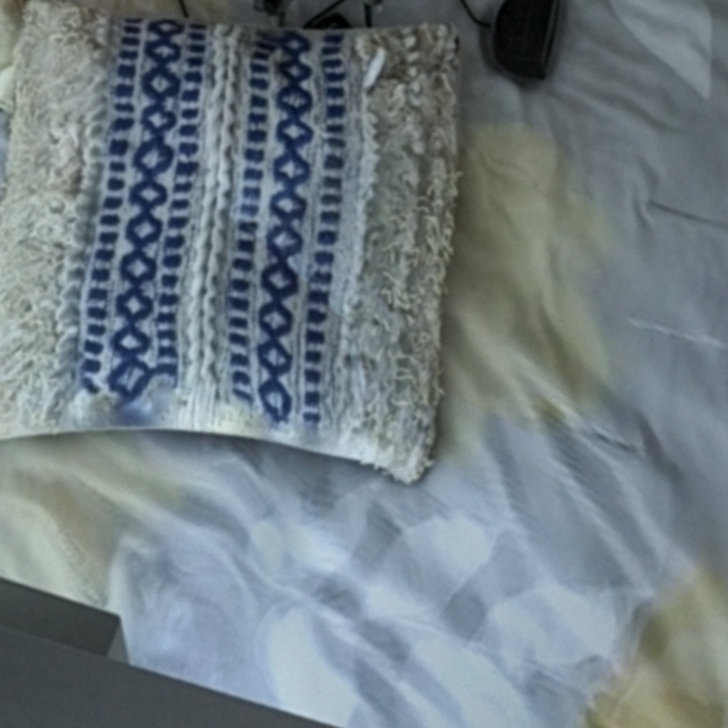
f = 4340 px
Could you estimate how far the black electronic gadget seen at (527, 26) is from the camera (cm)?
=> Around 467 cm.
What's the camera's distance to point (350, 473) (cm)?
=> The depth is 450 cm.
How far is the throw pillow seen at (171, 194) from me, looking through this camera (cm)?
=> Roughly 451 cm.
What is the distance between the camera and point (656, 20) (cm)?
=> 470 cm.
